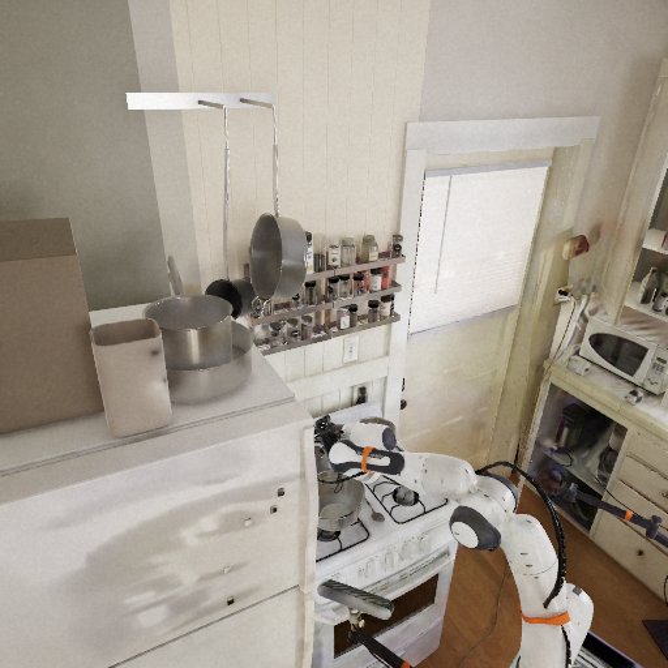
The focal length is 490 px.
The extra depth of the drawer at (652, 569) over the saucepan at (225, 288) is 0.9 metres.
Along the camera's viewing axis, the bottle at (651, 285) is 2.5 metres out.
In camera coordinates, the point at (516, 5) has a depth of 1.7 metres.
